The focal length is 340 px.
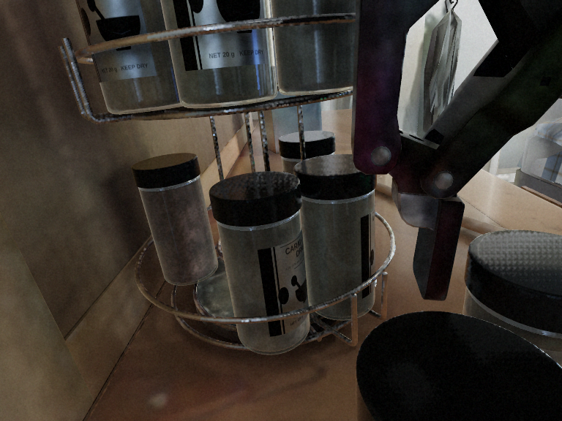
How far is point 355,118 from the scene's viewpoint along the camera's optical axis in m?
0.09

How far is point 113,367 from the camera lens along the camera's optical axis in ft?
0.66

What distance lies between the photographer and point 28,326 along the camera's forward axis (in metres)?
0.15

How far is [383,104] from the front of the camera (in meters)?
0.09

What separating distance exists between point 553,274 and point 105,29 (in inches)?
7.11

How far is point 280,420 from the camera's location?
16.3 cm

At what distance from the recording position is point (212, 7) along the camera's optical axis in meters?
0.12

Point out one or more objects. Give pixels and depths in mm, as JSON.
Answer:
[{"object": "metal spice rack", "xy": [85, 104], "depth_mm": 150}]

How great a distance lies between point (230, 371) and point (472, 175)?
0.16 m

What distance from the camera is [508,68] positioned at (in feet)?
0.34

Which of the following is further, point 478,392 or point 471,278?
point 471,278

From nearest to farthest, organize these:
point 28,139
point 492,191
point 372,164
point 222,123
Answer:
1. point 372,164
2. point 28,139
3. point 492,191
4. point 222,123

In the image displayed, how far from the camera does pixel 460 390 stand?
7.1 cm

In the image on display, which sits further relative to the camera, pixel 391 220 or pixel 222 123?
pixel 222 123

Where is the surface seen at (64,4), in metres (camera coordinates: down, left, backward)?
(-0.123, 0.128, -0.203)

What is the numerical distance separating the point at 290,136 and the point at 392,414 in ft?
0.75

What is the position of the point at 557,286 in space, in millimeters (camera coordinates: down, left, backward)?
(22, -80, -99)

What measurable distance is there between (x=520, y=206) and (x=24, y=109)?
43.2cm
